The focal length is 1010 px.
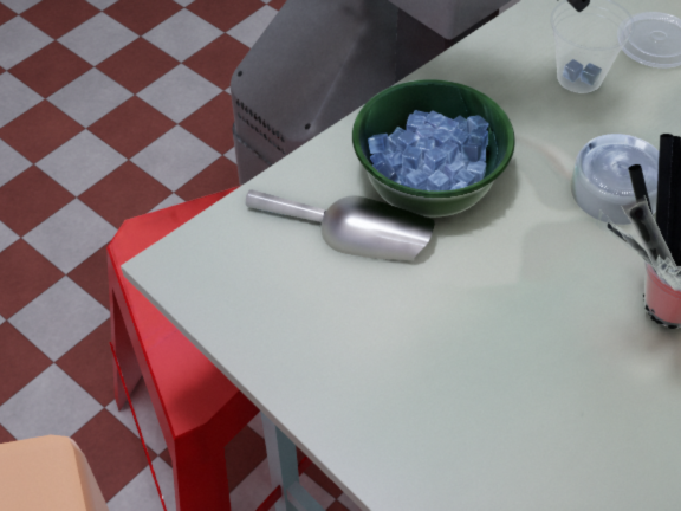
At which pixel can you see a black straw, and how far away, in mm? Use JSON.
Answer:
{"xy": [662, 150], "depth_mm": 937}

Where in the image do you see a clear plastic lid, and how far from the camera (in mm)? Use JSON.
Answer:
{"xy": [655, 27], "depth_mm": 1275}

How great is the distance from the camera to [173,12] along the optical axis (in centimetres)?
247.4

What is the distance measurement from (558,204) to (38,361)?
112.4 cm

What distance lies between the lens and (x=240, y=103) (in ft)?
5.866

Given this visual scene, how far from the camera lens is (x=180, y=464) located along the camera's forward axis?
1285 millimetres

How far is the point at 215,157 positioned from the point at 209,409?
992 mm

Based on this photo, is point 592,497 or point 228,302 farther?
point 228,302

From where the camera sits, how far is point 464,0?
4.809 ft

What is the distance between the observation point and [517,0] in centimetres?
248.8

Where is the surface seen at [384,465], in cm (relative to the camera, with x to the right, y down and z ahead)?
(4.0, 19.2, 92.4)

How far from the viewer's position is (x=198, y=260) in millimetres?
1071

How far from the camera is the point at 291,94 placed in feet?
5.718

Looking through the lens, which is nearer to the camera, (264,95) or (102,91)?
(264,95)

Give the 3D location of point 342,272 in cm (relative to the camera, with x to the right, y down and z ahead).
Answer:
(0.2, 1.8, 105.9)

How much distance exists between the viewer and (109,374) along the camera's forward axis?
72.78 inches

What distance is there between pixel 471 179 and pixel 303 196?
186 mm

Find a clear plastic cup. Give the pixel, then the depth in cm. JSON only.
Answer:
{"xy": [578, 68], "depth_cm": 117.7}

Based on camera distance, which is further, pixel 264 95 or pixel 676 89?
pixel 264 95

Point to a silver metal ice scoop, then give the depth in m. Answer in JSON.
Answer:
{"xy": [371, 219], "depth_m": 1.061}

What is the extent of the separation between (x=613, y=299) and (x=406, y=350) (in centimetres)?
22.2
